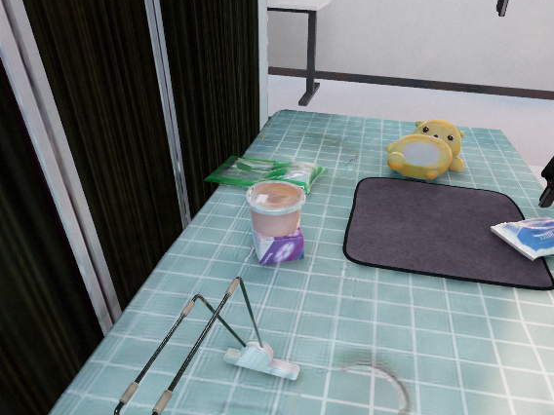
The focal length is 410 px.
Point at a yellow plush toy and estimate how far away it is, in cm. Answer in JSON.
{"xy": [426, 163], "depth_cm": 80.2}
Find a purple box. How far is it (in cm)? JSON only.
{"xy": [272, 249], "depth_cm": 58.7}
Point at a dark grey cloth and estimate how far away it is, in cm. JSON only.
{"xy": [451, 234], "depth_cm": 68.0}
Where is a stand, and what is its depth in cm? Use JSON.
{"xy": [257, 355], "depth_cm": 43.3}
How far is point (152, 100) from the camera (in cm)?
96.5
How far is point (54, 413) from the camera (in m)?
0.399
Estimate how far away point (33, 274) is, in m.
0.625
